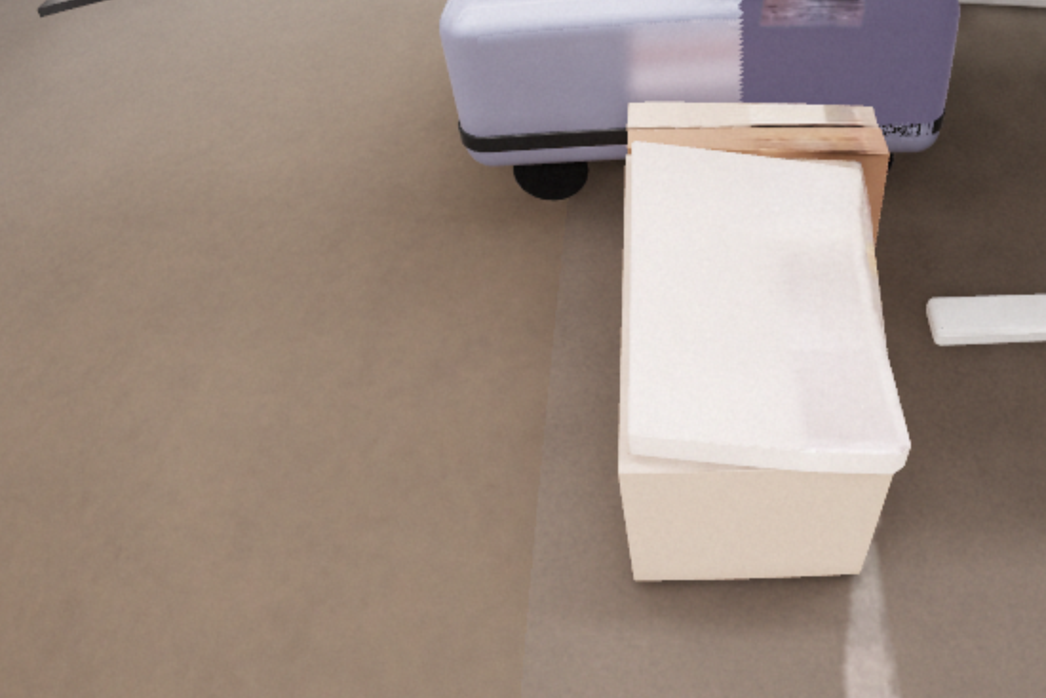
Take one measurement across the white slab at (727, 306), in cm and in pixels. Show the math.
Real size ≈ 24.3 cm
Edge pixels: (629, 305), (876, 309)
Apparent size = √((876 − 629)² + (309 − 305)²) = 247 px
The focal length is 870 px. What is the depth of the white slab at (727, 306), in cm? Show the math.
Depth = focal length × real size ÷ apparent size = 870 × 24.3 ÷ 247 = 85.6 cm
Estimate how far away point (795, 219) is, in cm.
91.5
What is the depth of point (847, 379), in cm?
76.4
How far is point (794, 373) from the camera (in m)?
0.77
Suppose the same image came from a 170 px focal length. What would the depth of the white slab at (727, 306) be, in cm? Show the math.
Depth = focal length × real size ÷ apparent size = 170 × 24.3 ÷ 247 = 16.7 cm
